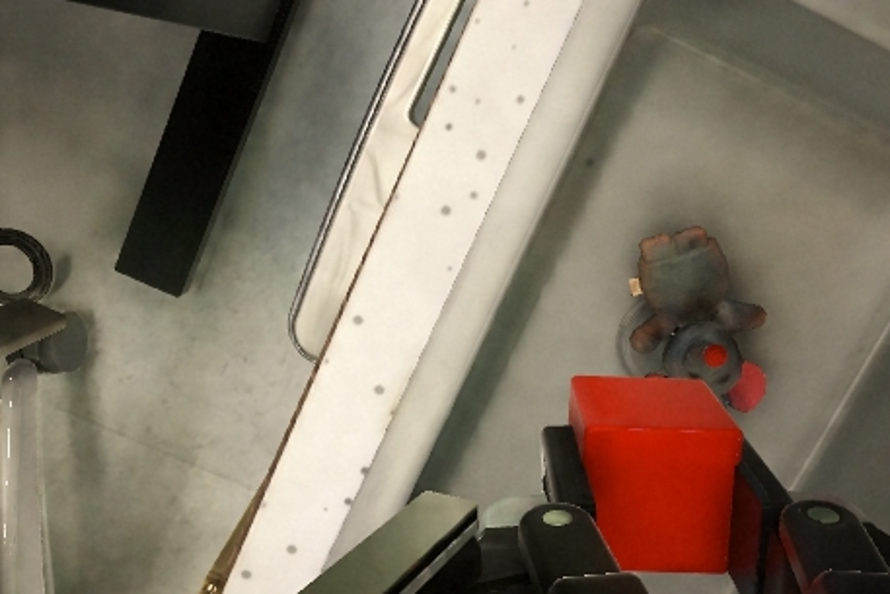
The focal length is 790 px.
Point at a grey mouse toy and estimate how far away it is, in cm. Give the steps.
Pixel: (709, 324)
Opposite edges: (648, 317), (764, 320)
Size in pixels = √((764 - 648)² + (320 - 317)²) = 116 px
Actual size ≈ 4.2 cm
Depth = focal length × actual size / size in pixels = 790 × 4.2 / 116 = 28.6 cm
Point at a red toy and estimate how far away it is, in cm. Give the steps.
Pixel: (645, 466)
Opposite edges: (651, 572), (657, 378)
Size in pixels = √((657 - 651)² + (572 - 378)²) = 194 px
Actual size ≈ 3.9 cm
Depth = focal length × actual size / size in pixels = 790 × 3.9 / 194 = 15.9 cm
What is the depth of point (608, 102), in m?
0.289
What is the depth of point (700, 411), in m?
0.153
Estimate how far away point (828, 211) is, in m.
0.299
